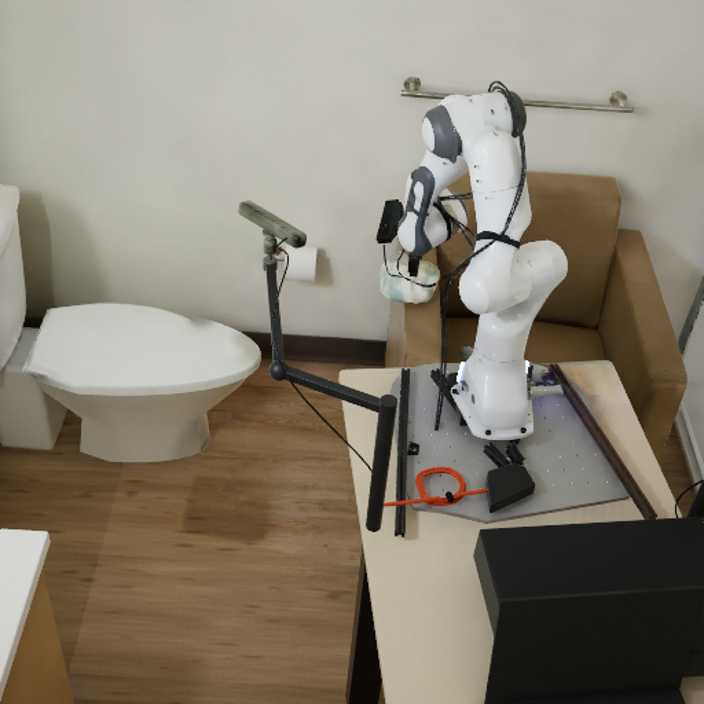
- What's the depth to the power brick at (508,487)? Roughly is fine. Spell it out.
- Two hundred eight centimetres.
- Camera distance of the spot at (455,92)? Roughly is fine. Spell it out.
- Two hundred ninety centimetres.
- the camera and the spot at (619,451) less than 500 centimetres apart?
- Yep.
